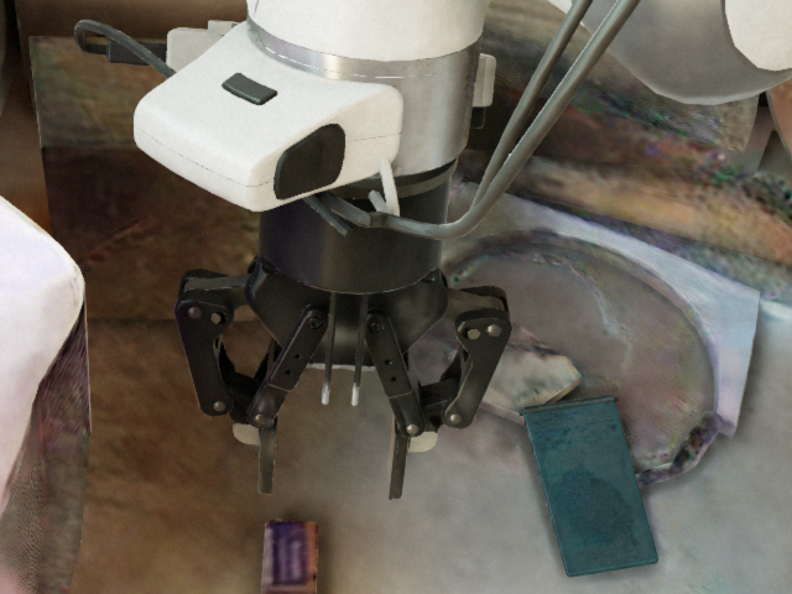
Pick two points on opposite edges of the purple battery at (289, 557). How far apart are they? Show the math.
Actual size ≈ 2.5 cm
Edges: (263, 556), (316, 558)
Apparent size = √((316 − 263)² + (558 − 556)²) = 53 px
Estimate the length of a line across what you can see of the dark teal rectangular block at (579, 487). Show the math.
Actual size ≈ 4.8 cm
Edges: (545, 496), (634, 474)
Apparent size = √((634 − 545)² + (496 − 474)²) = 92 px
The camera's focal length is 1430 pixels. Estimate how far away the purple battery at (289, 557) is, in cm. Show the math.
Depth = focal length × actual size ÷ apparent size = 1430 × 2.5 ÷ 53 = 67.5 cm
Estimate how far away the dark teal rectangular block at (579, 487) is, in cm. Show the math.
Depth = focal length × actual size ÷ apparent size = 1430 × 4.8 ÷ 92 = 74.6 cm
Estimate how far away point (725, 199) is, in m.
0.860
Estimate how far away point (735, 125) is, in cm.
79.4
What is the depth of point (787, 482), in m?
0.763
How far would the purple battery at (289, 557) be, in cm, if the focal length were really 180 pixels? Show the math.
Depth = focal length × actual size ÷ apparent size = 180 × 2.5 ÷ 53 = 8.5 cm
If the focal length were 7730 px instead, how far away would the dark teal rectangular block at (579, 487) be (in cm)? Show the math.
Depth = focal length × actual size ÷ apparent size = 7730 × 4.8 ÷ 92 = 403.3 cm
